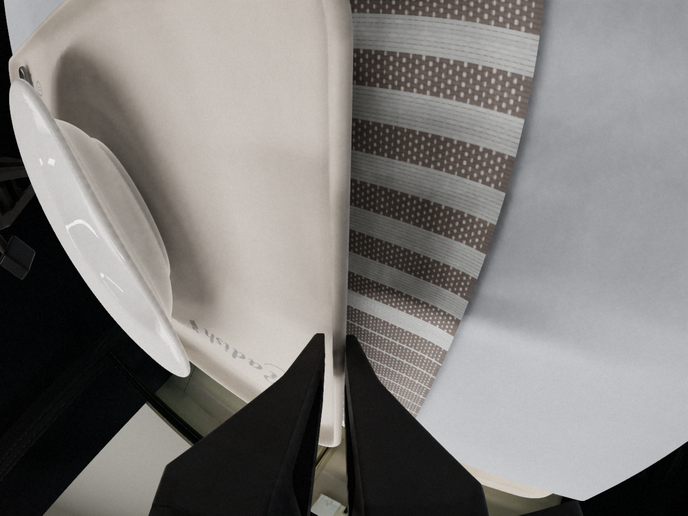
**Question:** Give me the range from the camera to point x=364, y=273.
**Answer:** Point x=364, y=273 is at a depth of 141 millimeters.

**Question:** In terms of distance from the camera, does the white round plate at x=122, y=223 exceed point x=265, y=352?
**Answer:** no

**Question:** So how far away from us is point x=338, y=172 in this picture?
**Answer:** The camera is separated from point x=338, y=172 by 62 millimeters.

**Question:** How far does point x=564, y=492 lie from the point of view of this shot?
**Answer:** The picture puts point x=564, y=492 at a depth of 166 millimeters.

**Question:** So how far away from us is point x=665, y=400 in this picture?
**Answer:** Relative to the camera, point x=665, y=400 sits at a depth of 90 millimeters.

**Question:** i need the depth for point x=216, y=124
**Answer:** From where the picture was taken, point x=216, y=124 is about 90 millimeters away.

